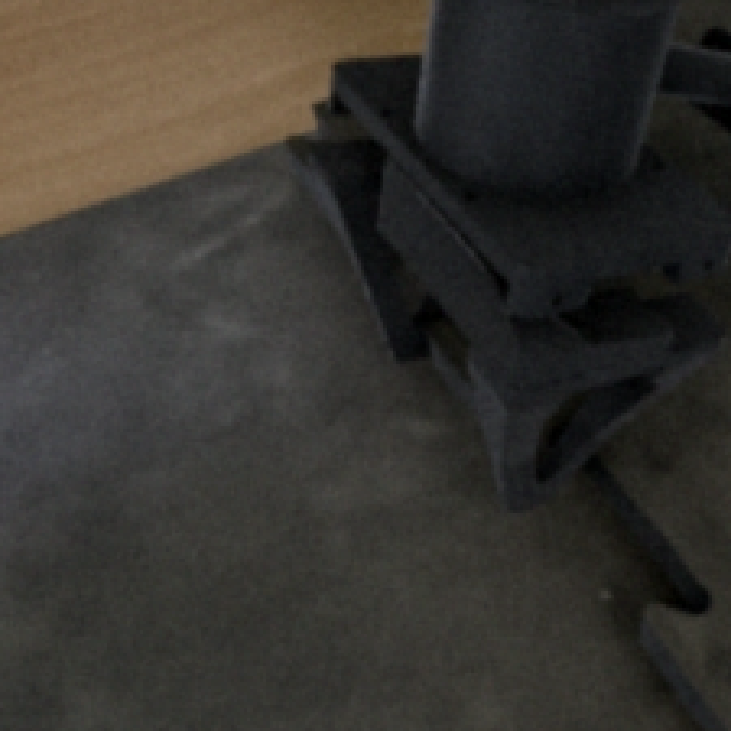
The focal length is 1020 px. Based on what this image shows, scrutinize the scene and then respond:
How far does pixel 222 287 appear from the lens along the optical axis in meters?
0.420

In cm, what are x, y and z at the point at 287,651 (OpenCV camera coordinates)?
(-2.2, 8.5, 31.7)

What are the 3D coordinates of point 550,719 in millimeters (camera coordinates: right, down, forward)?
(53, 100, 288)

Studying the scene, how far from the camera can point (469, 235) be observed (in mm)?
227

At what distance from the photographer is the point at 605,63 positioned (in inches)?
8.39

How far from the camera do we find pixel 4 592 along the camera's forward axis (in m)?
0.348

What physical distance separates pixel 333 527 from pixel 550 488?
82 mm

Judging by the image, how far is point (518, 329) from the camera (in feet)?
0.730

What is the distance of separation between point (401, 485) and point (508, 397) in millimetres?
125

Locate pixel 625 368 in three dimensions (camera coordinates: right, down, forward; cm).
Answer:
(6.2, 0.1, 23.6)

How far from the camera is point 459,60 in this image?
22.4 cm

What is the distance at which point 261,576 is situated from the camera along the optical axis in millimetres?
334

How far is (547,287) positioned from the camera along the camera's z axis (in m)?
0.215

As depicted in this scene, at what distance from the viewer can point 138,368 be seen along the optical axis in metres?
0.400
